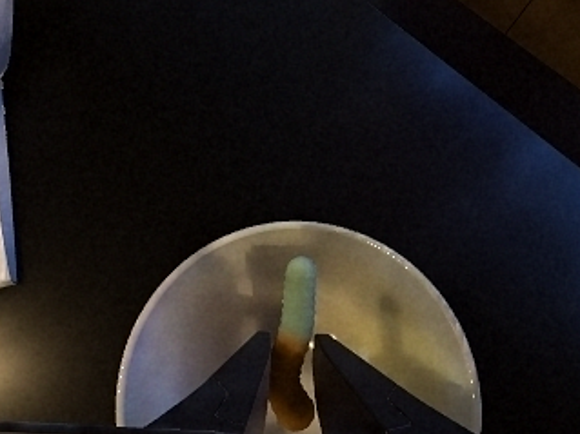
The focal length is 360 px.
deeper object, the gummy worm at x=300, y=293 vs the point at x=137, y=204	The point at x=137, y=204
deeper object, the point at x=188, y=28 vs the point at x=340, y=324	The point at x=188, y=28
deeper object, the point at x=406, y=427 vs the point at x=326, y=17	The point at x=326, y=17
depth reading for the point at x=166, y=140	8.7 inches
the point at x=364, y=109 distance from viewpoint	9.5 inches
